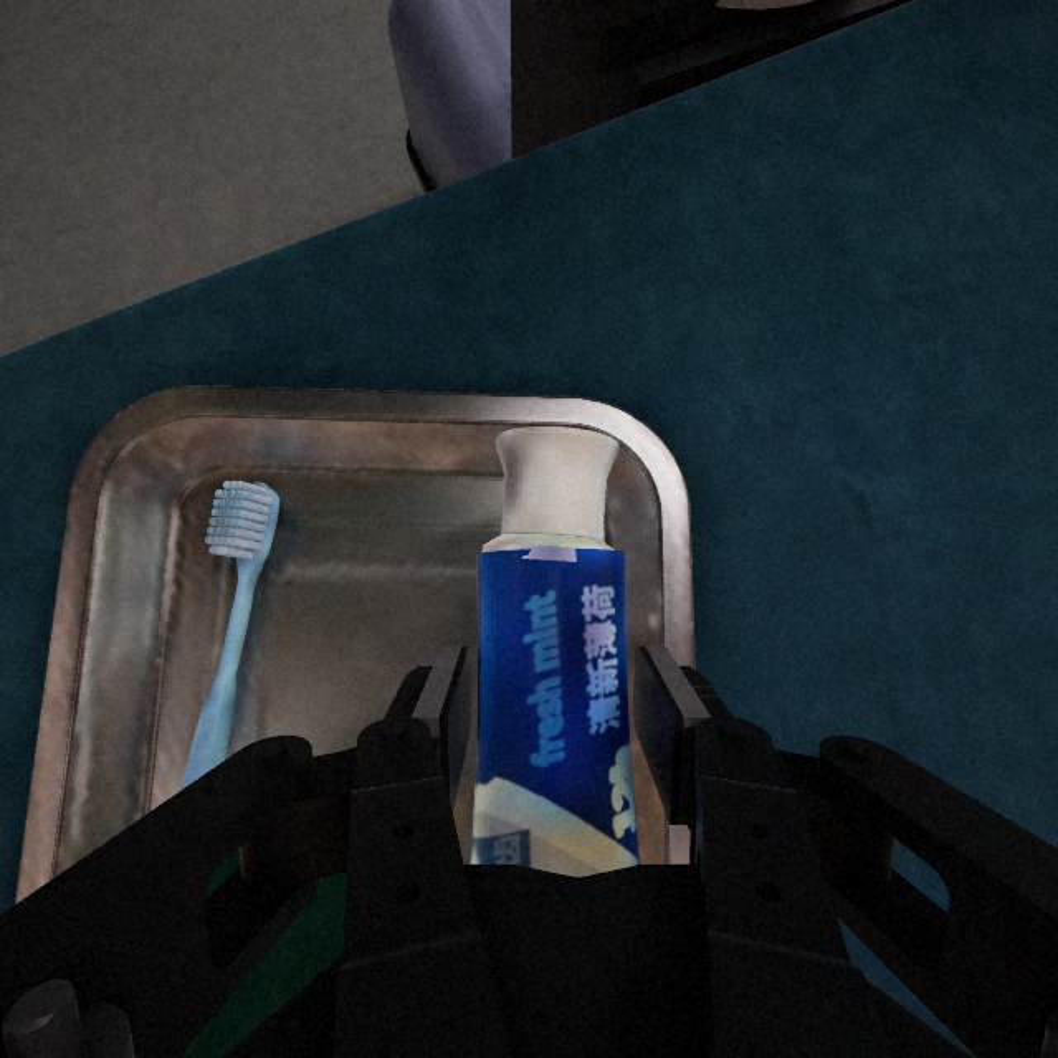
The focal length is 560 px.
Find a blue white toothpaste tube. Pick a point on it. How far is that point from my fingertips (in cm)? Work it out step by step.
Where the fingertips would meet: at (553, 692), depth ~ 13.5 cm
Blue white toothpaste tube: at (549, 622), depth ~ 12.2 cm
Ahead = object depth - fingertip depth = 12.2 - 13.5 = -1.3 cm
Right of the fingertips ~ -0.1 cm
Down from the fingertips ~ -1.9 cm
Straight-line distance = sqrt(ahead**2 + right**2 + down**2) = sqrt((-1.3)**2 + (-0.1)**2 + (-1.9)**2) = 2.3 cm
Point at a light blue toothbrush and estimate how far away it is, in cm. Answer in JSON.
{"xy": [252, 546], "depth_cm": 17.0}
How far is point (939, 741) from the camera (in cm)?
18.1
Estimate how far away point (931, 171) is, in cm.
21.2
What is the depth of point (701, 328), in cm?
20.0
